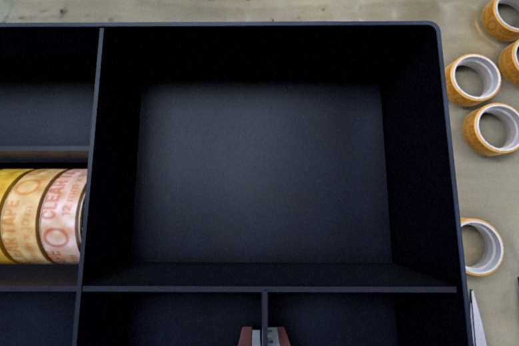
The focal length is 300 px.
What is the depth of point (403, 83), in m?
0.124
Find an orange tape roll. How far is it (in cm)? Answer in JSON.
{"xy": [472, 131], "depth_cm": 20.4}
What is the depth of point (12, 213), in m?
0.096
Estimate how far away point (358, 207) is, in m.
0.133
